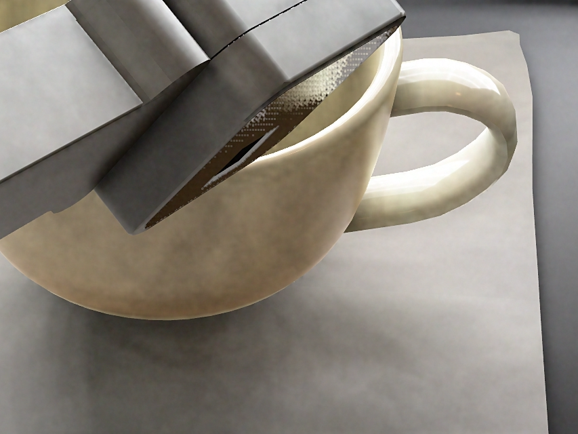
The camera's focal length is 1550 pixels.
* **foreground pick, point (521, 238) vs point (396, 11):** Point (396, 11).
* **point (396, 11) / point (284, 178) distance:** 3 inches.
* **point (185, 324) camera range:** 14 inches.
* **point (348, 422) depth estimate:** 13 inches.
